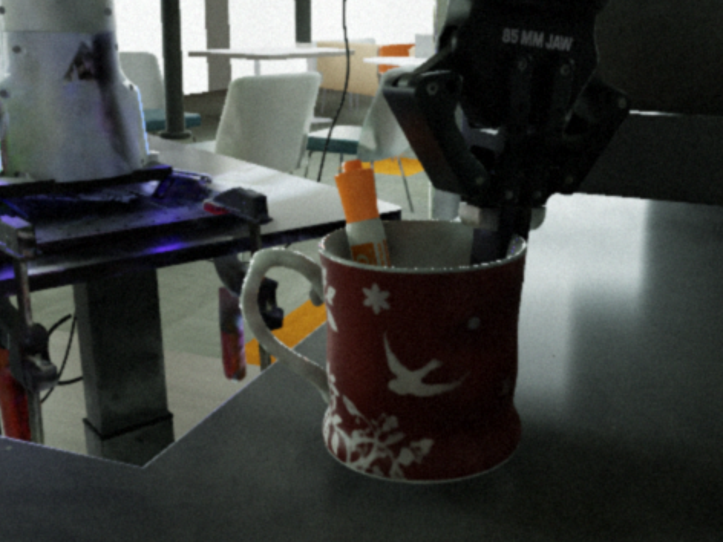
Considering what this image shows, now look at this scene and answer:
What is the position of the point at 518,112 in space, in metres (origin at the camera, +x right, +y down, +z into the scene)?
(0.068, -0.068, 0.343)

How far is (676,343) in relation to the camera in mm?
512

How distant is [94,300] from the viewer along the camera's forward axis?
782mm

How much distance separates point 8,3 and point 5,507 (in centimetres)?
56.5

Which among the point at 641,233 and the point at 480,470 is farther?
the point at 641,233

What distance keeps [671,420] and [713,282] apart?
0.843 ft

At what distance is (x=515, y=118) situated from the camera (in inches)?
13.48

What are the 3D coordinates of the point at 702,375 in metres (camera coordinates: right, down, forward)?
(0.200, 0.062, 0.466)

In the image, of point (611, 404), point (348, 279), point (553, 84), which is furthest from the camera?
point (611, 404)

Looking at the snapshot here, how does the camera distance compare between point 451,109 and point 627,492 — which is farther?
point 627,492

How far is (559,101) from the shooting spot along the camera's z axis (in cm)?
35.3

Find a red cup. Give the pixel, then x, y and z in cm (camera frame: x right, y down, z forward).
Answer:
(405, 372), at (1.8, 4.1, 32.8)

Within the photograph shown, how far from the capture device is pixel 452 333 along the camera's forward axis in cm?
32.2

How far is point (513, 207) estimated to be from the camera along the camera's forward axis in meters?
0.370

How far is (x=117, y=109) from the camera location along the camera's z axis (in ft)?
2.690

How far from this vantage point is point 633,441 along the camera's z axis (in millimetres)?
394

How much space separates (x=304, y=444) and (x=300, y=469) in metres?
0.022

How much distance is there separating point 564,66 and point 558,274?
0.323 m
